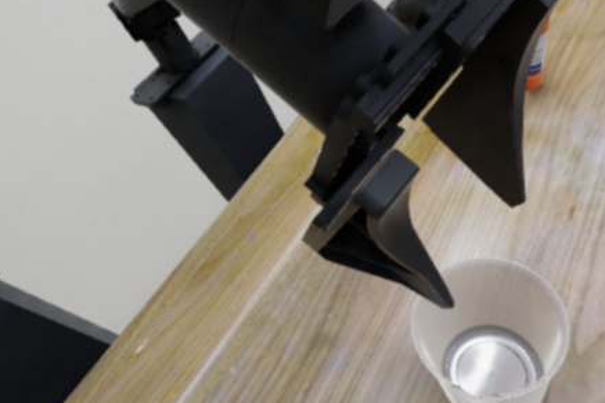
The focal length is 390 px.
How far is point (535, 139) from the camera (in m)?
0.378
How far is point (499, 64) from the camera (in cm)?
17.1
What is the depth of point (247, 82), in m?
0.698
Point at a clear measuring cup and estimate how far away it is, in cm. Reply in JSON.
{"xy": [481, 337], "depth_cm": 28.6}
